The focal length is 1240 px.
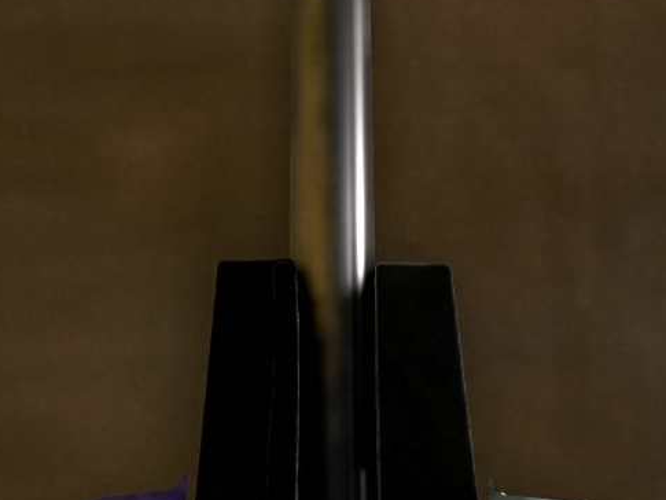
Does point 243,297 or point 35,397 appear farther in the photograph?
point 35,397

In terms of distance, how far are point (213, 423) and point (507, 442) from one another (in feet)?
0.17

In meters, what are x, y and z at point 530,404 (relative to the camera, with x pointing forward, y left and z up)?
(0.139, -0.022, -0.017)

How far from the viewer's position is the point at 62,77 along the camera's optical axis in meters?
0.15

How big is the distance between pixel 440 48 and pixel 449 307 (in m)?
0.05

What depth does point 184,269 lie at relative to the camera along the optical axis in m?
0.14

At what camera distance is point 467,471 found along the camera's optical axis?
9.2cm

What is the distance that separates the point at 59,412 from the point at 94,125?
3.5 cm

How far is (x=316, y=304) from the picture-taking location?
0.11 meters

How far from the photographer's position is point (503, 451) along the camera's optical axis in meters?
0.14

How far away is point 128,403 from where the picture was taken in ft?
0.46

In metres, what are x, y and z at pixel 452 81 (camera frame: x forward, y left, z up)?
(0.151, -0.015, 0.021)

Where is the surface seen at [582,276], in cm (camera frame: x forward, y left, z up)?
(14.3, -2.9, -0.3)

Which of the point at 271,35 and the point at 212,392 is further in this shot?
the point at 271,35

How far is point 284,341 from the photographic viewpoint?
0.10 m

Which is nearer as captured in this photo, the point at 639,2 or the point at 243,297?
the point at 243,297

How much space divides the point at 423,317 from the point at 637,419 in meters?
0.04

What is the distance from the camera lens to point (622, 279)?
0.14 meters

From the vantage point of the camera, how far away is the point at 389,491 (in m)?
0.09

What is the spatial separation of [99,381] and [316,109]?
4.4cm

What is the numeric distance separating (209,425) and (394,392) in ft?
0.05
